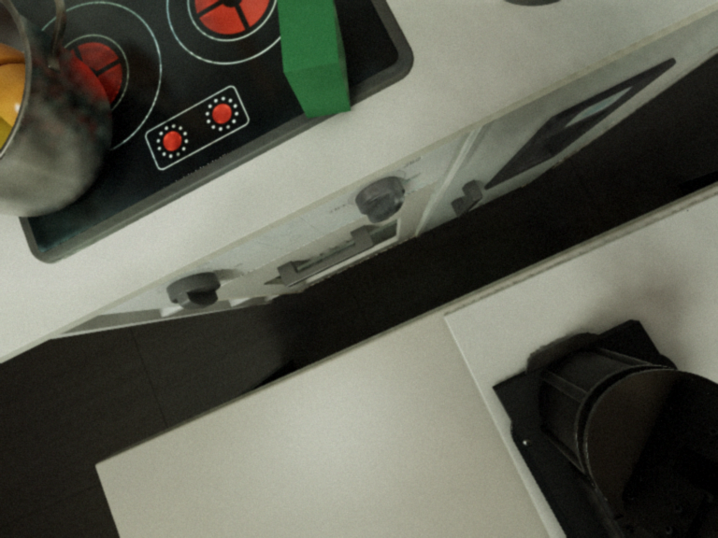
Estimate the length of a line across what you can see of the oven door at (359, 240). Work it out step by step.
True span ≈ 29.6 cm
Edge pixels: (245, 296), (425, 208)
Span in pixels = √((425 - 245)² + (296 - 208)²) = 200 px
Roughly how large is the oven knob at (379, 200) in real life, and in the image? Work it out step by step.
True span ≈ 3.9 cm
Edge pixels: (360, 210), (404, 188)
Span in pixels = √((404 - 360)² + (210 - 188)²) = 49 px
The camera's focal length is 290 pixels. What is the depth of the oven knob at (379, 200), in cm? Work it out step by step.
Distance = focal length × true span / span in pixels = 290 × 3.9 / 49 = 23.1 cm
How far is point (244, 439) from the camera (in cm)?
30.0
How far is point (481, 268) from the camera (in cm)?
69.7
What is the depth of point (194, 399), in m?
0.765
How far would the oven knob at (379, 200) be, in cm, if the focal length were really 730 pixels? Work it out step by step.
Distance = focal length × true span / span in pixels = 730 × 3.9 / 49 = 58.1 cm
